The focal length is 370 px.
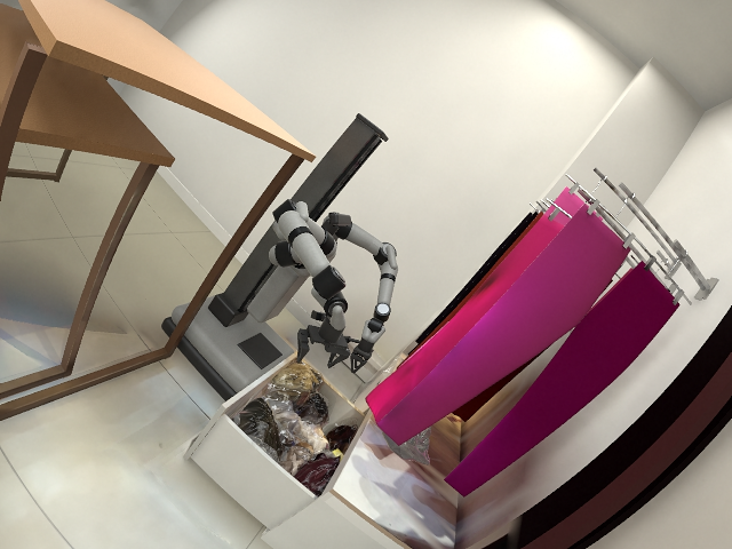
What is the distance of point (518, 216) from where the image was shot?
81.15 inches

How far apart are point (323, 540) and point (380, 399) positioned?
1.755 feet

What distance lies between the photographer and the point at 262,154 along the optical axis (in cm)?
240.9

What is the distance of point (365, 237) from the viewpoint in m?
1.554

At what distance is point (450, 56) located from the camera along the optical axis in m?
2.033

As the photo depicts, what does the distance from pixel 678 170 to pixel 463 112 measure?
1332 millimetres

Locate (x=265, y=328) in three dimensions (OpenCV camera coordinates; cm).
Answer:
(-48.3, 26.2, 172.6)

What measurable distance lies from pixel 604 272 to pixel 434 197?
4.593ft

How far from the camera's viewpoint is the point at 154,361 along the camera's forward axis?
1.283m

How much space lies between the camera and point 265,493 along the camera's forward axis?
0.990 meters

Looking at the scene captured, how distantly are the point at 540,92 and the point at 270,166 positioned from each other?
6.047 feet

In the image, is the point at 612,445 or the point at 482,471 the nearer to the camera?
the point at 612,445

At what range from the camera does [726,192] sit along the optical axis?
92.0 cm

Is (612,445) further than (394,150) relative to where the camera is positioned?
No

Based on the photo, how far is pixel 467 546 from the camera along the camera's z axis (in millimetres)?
918

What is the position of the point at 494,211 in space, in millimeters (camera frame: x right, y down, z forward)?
(767, -379, 2093)

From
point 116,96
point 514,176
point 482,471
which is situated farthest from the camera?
point 514,176
